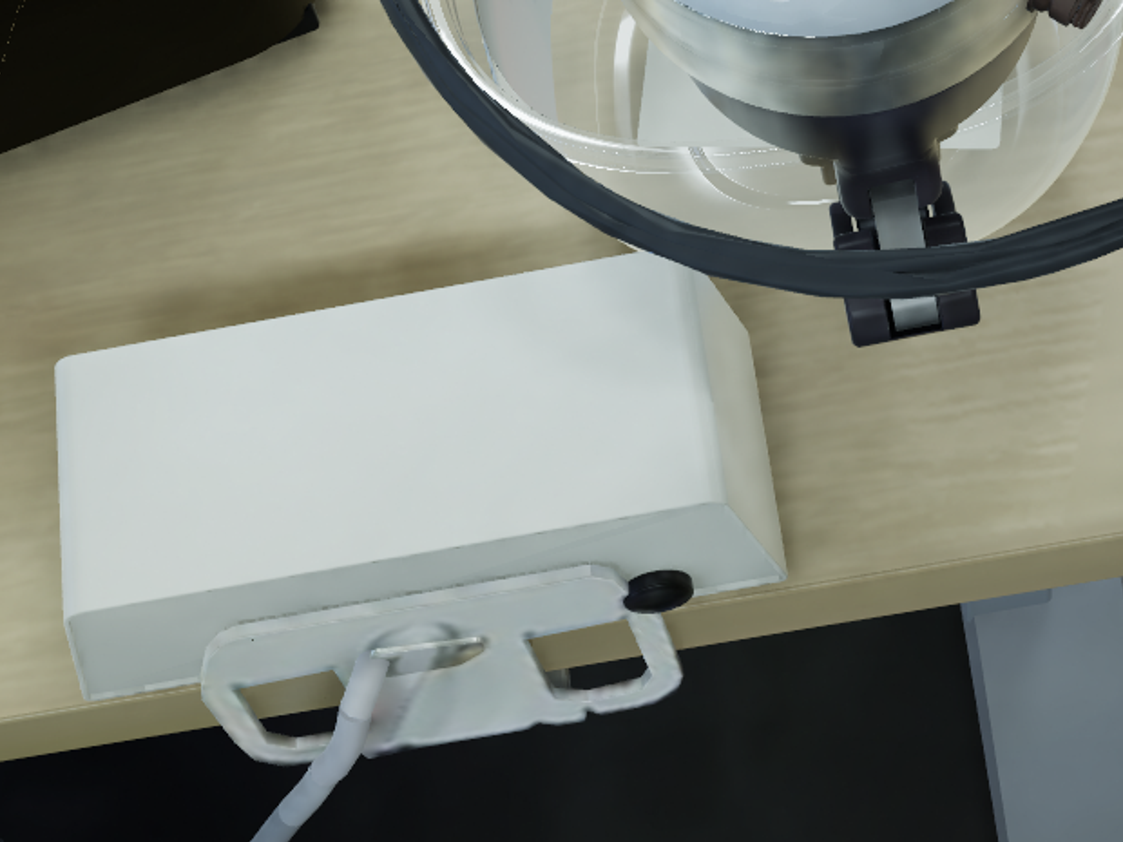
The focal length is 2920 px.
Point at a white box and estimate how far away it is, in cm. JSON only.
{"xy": [491, 442], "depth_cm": 73.6}
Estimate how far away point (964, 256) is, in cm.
47.4
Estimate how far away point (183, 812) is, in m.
1.57
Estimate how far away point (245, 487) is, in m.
0.74
